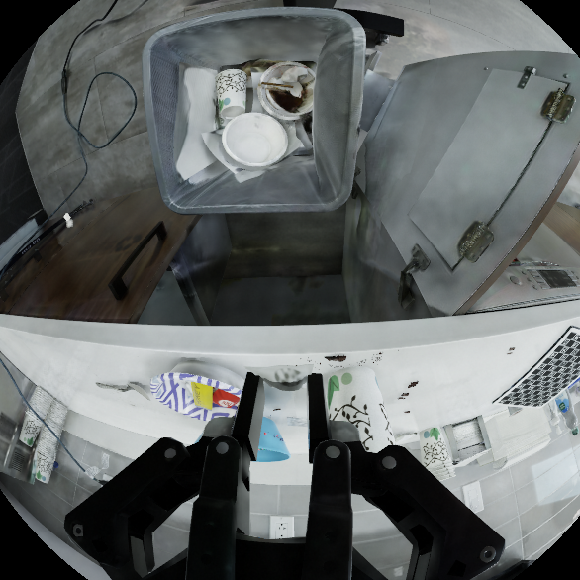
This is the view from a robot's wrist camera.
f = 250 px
Input: Would you say the small grey packet near <286, 380> or the open cabinet door near <489, 124> is farther from the camera?
Output: open cabinet door
Input: Which one is farther, camera-wise: the checkered board near <560, 367> or point <463, 493>?
Output: point <463, 493>
Input: For this image, determine the depth of point <179, 338>. (Unit: meters)
Output: 0.280
